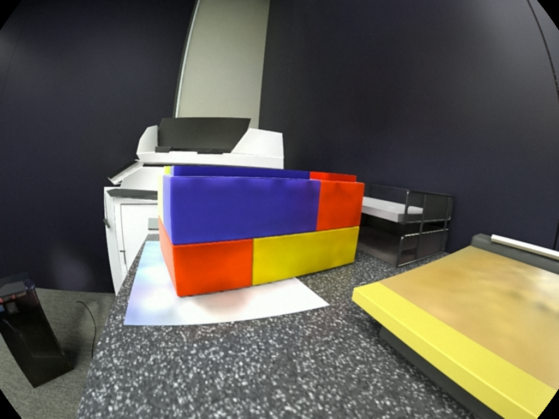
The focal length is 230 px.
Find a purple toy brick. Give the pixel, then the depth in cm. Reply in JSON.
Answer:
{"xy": [221, 194], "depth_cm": 23.5}

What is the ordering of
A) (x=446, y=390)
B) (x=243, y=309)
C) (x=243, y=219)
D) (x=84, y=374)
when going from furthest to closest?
(x=84, y=374) > (x=243, y=219) > (x=243, y=309) > (x=446, y=390)

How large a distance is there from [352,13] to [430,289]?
98.3 centimetres

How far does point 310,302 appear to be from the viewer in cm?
24.6

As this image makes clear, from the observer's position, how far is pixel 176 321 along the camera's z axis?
0.188m

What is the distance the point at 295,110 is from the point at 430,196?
36.84 inches

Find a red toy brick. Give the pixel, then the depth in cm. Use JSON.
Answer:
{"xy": [341, 189], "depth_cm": 32.2}

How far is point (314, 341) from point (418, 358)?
0.093 meters

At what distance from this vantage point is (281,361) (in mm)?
153

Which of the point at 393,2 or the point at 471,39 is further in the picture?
the point at 393,2

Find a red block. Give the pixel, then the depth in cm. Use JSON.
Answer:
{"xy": [184, 273], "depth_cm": 22.8}

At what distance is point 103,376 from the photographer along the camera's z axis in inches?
3.89

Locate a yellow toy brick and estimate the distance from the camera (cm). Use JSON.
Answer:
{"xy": [301, 256], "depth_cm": 30.7}

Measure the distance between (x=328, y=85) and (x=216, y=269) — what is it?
0.880 metres

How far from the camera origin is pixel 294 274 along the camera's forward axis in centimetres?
30.7

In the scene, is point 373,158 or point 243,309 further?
point 373,158

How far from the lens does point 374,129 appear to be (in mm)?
638

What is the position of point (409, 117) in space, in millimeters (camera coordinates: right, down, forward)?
(347, -248, 511)

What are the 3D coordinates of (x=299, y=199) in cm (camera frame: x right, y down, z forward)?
(2.6, -1.3, 28.8)

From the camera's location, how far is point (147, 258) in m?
0.324

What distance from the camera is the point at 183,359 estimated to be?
14.2 cm
